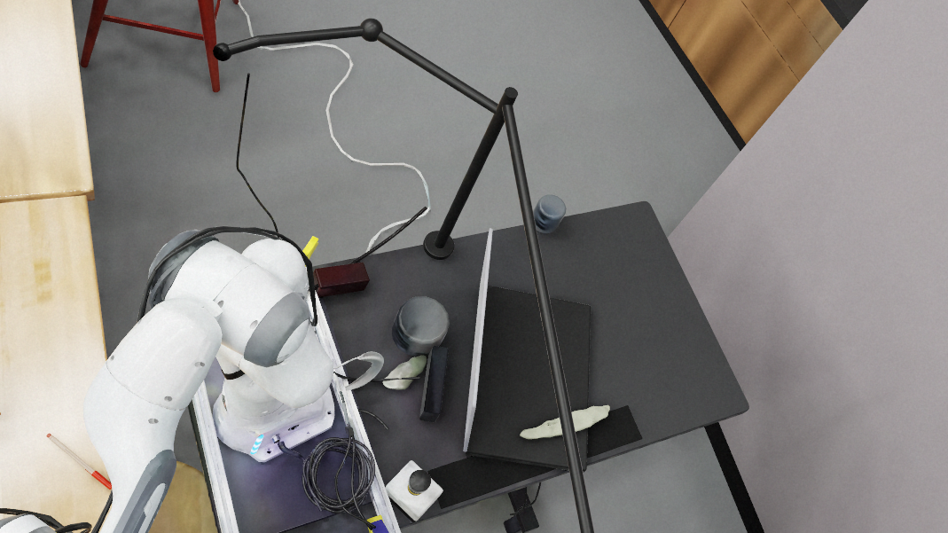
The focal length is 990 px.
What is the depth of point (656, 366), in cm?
224.1
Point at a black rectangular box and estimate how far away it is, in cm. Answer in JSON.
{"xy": [429, 414], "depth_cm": 195.9}
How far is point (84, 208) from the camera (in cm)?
194.0
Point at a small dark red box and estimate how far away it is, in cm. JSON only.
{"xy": [339, 278], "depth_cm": 204.2}
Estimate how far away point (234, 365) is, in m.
1.625
